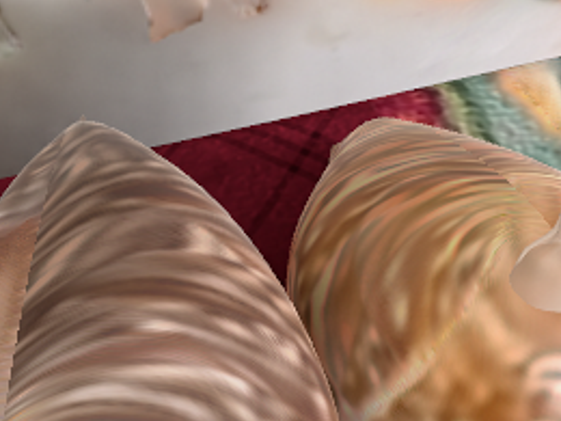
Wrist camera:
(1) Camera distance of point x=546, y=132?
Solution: 9.3 in.
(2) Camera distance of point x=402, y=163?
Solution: 6.0 in.
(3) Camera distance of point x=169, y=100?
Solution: 15.1 in.
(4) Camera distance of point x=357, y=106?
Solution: 9.4 in.
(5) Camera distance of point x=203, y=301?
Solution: 4.0 in.
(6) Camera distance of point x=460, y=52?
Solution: 15.5 in.
